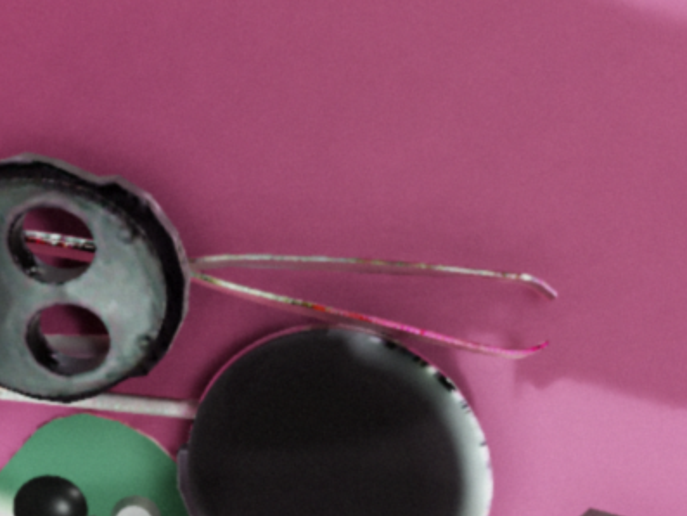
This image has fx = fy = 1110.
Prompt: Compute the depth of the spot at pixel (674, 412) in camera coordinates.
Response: Estimated at 14.6 centimeters.

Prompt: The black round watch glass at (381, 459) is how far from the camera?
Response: Estimated at 14.2 centimeters.

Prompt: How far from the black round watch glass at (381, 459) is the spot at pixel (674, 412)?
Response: That's roughly 4.0 centimeters.

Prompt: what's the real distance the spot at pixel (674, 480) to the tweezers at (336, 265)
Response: Straight line: 5.4 centimeters.

